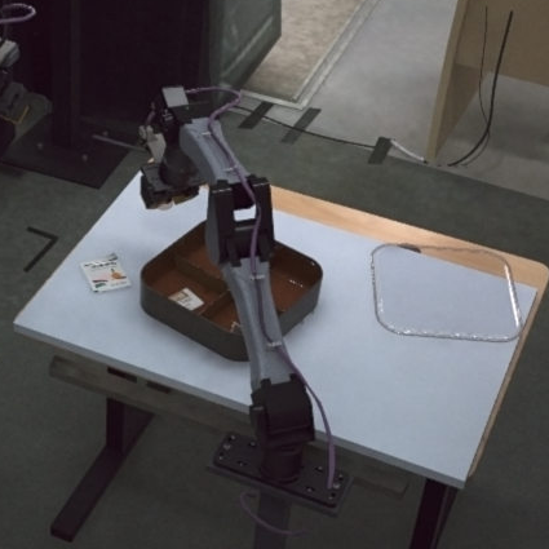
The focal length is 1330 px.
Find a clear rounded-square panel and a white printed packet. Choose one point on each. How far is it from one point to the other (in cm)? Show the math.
Clear rounded-square panel: pixel (476, 309), depth ≈ 233.5 cm
White printed packet: pixel (100, 273), depth ≈ 237.5 cm
Offset across the image ≈ 66.6 cm
Depth offset = 237.5 - 233.5 = 4.0 cm
Distance = √(offset across the image² + depth offset²) = √(66.6² + 4.0²) = 66.7 cm
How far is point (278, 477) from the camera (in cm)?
198.0
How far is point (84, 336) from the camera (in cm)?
225.2
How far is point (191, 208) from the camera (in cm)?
254.8
